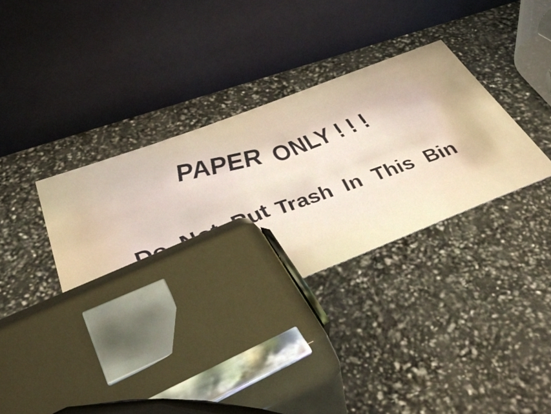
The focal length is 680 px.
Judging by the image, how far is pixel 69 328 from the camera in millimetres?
232

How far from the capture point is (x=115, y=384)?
21.8 centimetres

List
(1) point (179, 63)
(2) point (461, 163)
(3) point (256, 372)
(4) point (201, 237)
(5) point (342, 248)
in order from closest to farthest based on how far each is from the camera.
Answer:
(3) point (256, 372) → (4) point (201, 237) → (5) point (342, 248) → (2) point (461, 163) → (1) point (179, 63)

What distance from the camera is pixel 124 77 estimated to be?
40.4 centimetres

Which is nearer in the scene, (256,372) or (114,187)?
(256,372)

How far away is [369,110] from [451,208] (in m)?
0.085

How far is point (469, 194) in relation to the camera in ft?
1.204

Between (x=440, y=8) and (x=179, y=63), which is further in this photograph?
(x=440, y=8)

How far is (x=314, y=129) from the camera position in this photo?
0.406 metres

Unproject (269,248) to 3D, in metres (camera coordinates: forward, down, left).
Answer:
(0.247, 0.015, 0.002)

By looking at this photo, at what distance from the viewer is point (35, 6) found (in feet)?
1.156

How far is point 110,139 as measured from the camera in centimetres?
41.9

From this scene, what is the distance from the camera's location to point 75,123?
41.8 cm

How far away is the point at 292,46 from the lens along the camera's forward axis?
42.9 centimetres

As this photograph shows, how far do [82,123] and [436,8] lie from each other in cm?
23.9

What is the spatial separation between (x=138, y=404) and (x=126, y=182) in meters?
0.274

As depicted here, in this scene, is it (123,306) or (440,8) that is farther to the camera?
(440,8)

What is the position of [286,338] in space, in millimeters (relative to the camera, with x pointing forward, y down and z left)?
(223, 43, -4)

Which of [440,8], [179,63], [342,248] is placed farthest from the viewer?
[440,8]

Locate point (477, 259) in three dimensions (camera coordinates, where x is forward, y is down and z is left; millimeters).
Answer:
(344, 27, -103)

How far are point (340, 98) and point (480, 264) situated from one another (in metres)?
0.139

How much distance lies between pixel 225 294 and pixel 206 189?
6.20 inches

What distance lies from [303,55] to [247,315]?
249mm
